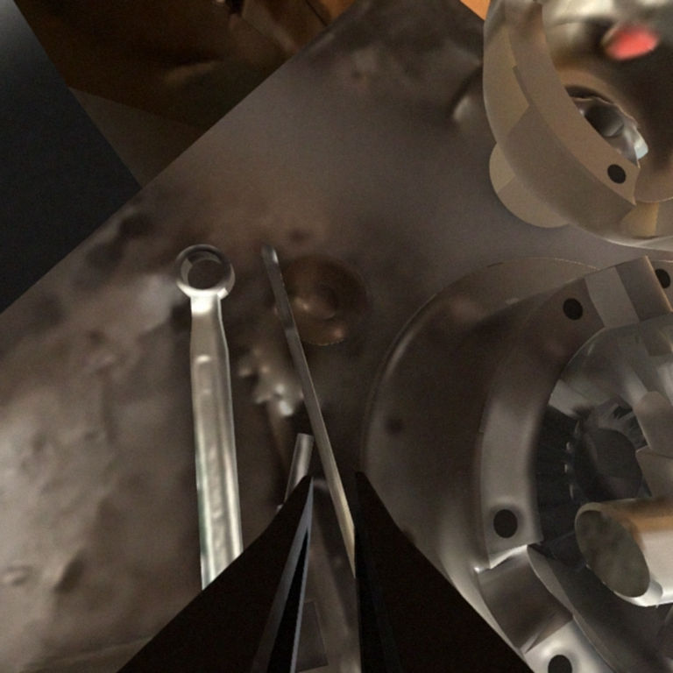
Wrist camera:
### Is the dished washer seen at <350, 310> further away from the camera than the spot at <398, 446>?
Yes

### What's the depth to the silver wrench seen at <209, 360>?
~14.3 centimetres

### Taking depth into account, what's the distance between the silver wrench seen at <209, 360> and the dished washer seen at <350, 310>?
~7.5 centimetres

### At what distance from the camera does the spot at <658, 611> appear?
~12.1 centimetres

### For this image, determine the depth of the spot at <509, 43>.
~11.5 centimetres

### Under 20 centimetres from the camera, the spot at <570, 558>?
Yes

